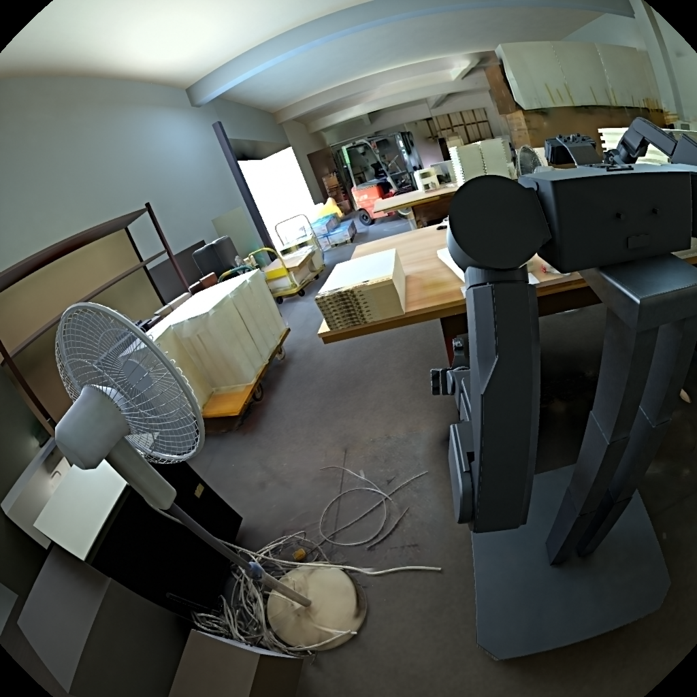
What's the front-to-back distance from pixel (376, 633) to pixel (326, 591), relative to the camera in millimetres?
170
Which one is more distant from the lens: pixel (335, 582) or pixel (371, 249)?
pixel (371, 249)
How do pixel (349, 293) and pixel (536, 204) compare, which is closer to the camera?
pixel (536, 204)
